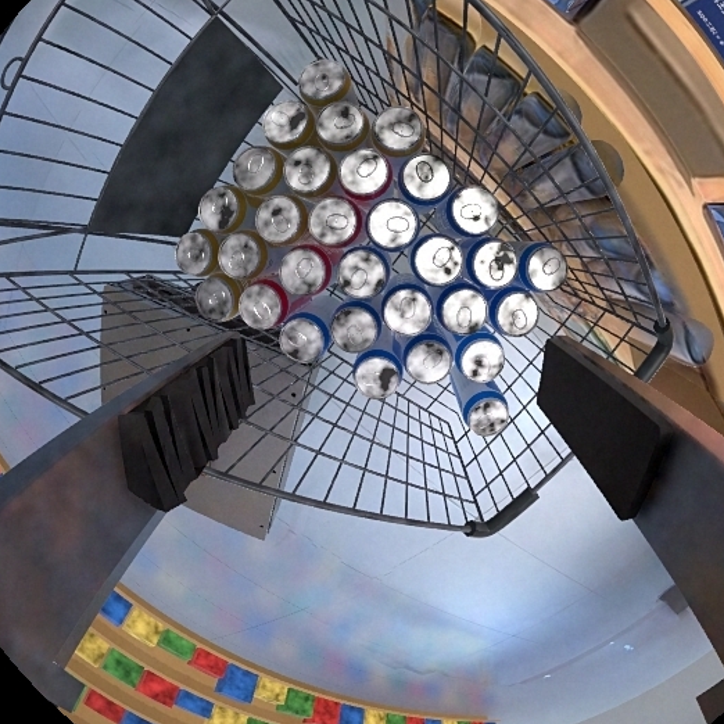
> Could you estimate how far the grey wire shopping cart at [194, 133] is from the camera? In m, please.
0.299 meters
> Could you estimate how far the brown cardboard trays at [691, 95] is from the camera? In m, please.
0.079 meters
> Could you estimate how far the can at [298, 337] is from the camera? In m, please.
0.410 meters
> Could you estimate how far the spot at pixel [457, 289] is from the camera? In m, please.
0.375 meters
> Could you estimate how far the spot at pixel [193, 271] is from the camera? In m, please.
0.395 meters
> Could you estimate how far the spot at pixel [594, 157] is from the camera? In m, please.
0.169 meters
